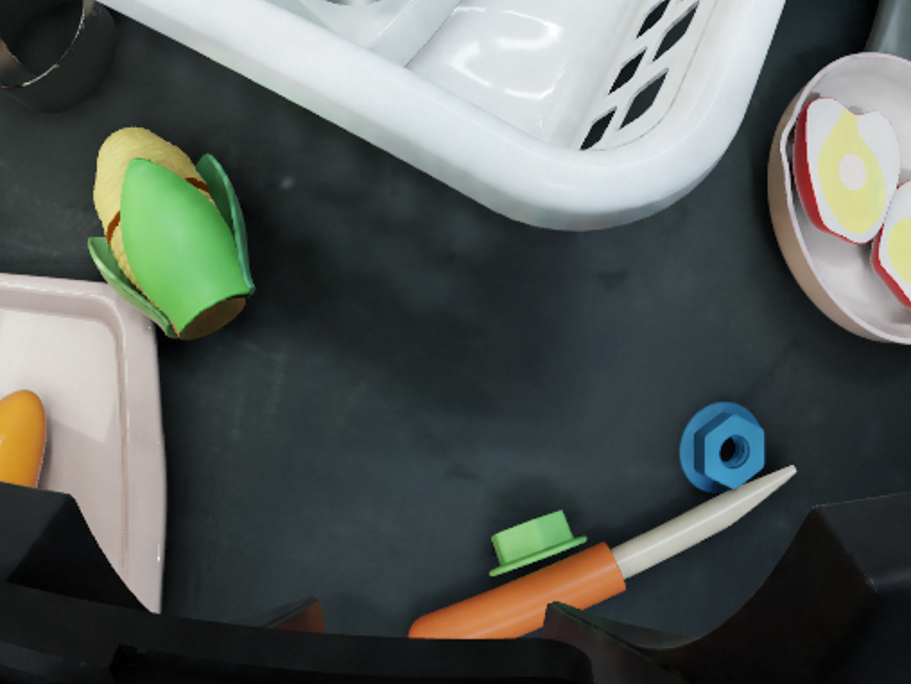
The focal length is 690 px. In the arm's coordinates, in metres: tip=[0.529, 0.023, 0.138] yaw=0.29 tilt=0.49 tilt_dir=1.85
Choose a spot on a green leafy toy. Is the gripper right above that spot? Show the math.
Green leafy toy: at (189, 271)
Where the gripper would land: (431, 520)
Offset right in the image ~ -0.077 m
Offset up in the image ~ 0.084 m
Image right, in the arm's axes = (cos(yaw), sin(yaw)) = (cos(0.29), sin(0.29)) = (0.958, 0.286)
Image up, in the arm's axes = (-sin(yaw), cos(yaw)) = (-0.286, 0.958)
Move = offset right * image right + offset up * image up = -0.077 * (0.958, 0.286) + 0.084 * (-0.286, 0.958) = (-0.098, 0.058) m
Goal = tip + move = (0.529, 0.023) + (-0.098, 0.058) = (0.431, 0.081) m
Distance to move = sqrt((-0.098)**2 + 0.058**2) = 0.114 m
Lined up (within 0.02 m)? 0.114 >= 0.02, so no
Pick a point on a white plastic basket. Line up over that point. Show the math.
White plastic basket: at (513, 56)
Where the gripper would land: (431, 520)
Offset right in the image ~ 0.026 m
Offset up in the image ~ 0.173 m
Image right, in the arm's axes = (cos(yaw), sin(yaw)) = (cos(0.29), sin(0.29)) = (0.958, 0.286)
Image up, in the arm's axes = (-sin(yaw), cos(yaw)) = (-0.286, 0.958)
Move = offset right * image right + offset up * image up = 0.026 * (0.958, 0.286) + 0.173 * (-0.286, 0.958) = (-0.025, 0.173) m
Goal = tip + move = (0.529, 0.023) + (-0.025, 0.173) = (0.504, 0.196) m
Distance to move = sqrt((-0.025)**2 + 0.173**2) = 0.175 m
Lined up to begin with (within 0.02 m)? 0.175 >= 0.02, so no
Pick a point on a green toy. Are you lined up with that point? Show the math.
Green toy: at (533, 548)
Where the gripper would land: (431, 520)
Offset right in the image ~ 0.033 m
Offset up in the image ~ -0.001 m
Image right, in the arm's axes = (cos(yaw), sin(yaw)) = (cos(0.29), sin(0.29)) = (0.958, 0.286)
Image up, in the arm's axes = (-sin(yaw), cos(yaw)) = (-0.286, 0.958)
Move = offset right * image right + offset up * image up = 0.033 * (0.958, 0.286) + (-0.001) * (-0.286, 0.958) = (0.032, 0.008) m
Goal = tip + move = (0.529, 0.023) + (0.032, 0.008) = (0.561, 0.031) m
Distance to move = sqrt(0.032**2 + 0.008**2) = 0.033 m
Lined up (within 0.02 m)? 0.033 >= 0.02, so no
